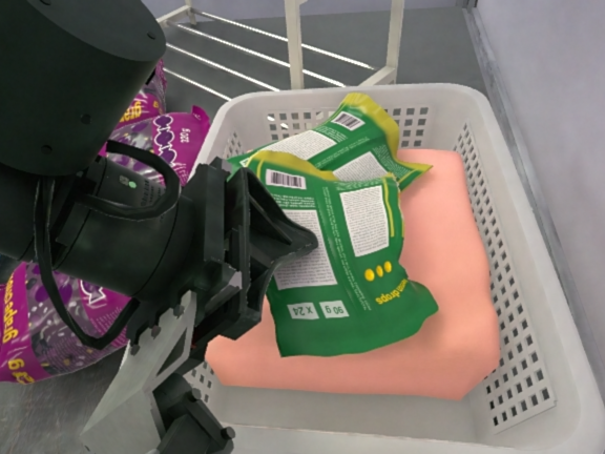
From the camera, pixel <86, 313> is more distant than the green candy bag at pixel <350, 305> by 0.050 m.
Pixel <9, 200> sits 0.163 m from the camera.
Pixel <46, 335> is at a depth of 0.332 m.
